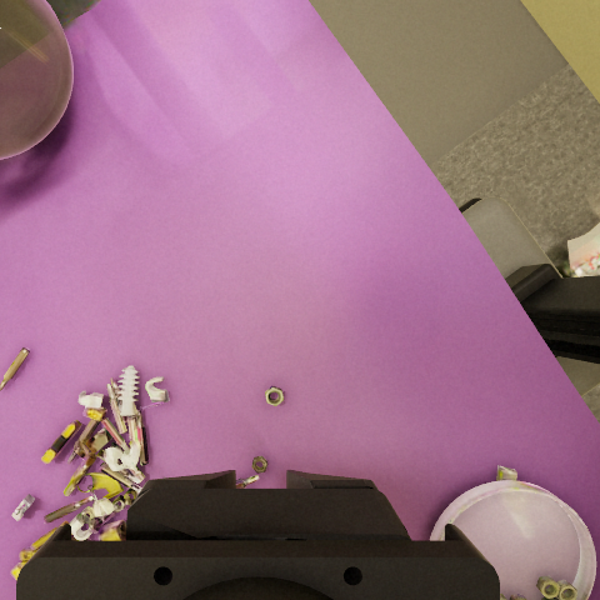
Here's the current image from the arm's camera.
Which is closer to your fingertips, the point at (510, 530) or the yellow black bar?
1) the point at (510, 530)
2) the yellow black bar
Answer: 2
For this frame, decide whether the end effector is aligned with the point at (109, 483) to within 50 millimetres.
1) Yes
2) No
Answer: 2
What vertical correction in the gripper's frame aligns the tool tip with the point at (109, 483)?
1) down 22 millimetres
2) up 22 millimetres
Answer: 1
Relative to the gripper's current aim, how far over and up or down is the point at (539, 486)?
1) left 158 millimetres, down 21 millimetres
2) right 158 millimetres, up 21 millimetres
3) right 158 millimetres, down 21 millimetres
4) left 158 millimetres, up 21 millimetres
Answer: 3
